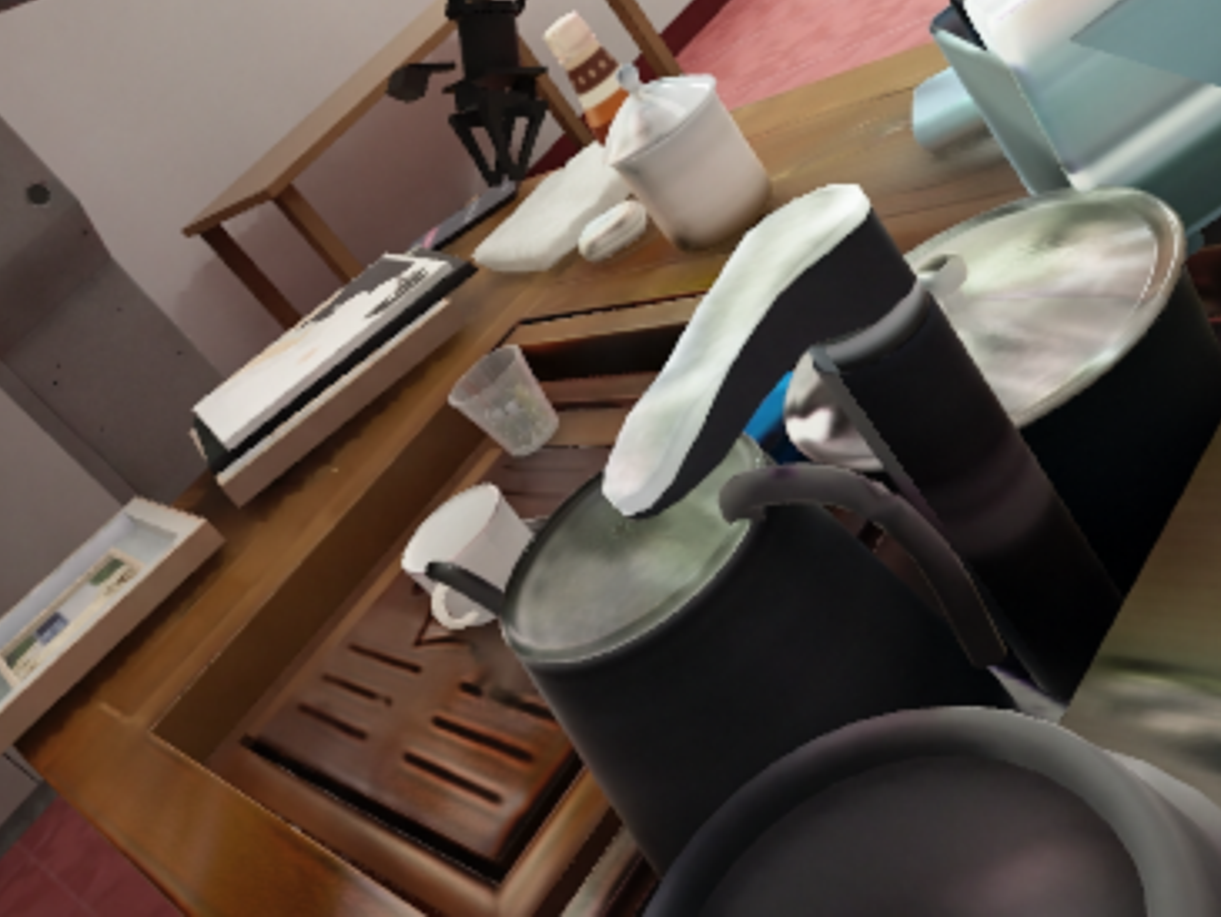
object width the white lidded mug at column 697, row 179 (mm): 81
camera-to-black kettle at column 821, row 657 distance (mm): 406
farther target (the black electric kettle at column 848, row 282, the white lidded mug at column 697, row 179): white lidded mug
